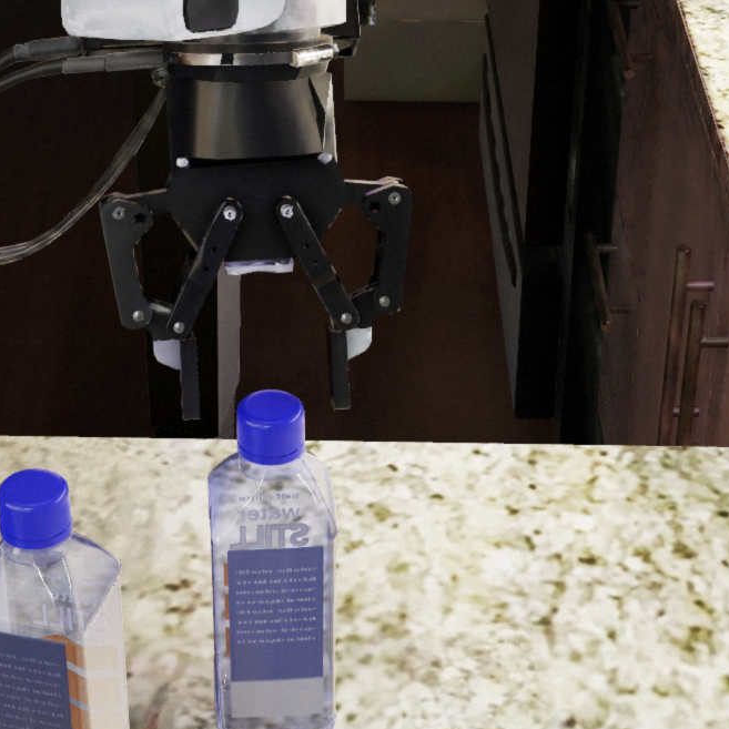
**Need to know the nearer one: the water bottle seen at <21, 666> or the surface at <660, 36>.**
the water bottle seen at <21, 666>

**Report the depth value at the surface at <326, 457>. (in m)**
around 1.31 m

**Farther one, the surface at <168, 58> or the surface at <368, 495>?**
the surface at <368, 495>

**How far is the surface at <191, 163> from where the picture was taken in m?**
around 0.99 m

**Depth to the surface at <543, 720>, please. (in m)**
around 1.12 m

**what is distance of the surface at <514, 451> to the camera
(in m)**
around 1.32 m

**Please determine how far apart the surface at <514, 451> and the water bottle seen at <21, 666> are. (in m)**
around 0.41 m

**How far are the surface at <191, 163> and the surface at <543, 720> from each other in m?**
around 0.34 m

